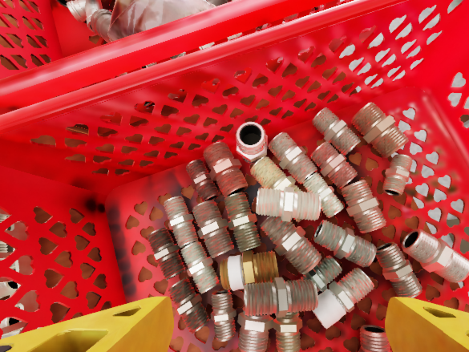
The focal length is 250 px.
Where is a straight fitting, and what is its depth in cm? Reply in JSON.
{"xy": [341, 171], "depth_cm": 18.6}
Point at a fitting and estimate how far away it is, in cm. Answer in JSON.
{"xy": [323, 119], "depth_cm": 19.7}
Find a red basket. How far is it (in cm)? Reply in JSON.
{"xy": [32, 172], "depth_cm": 15.1}
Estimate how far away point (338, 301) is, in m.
0.168
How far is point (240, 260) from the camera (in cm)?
17.6
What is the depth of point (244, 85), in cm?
15.1
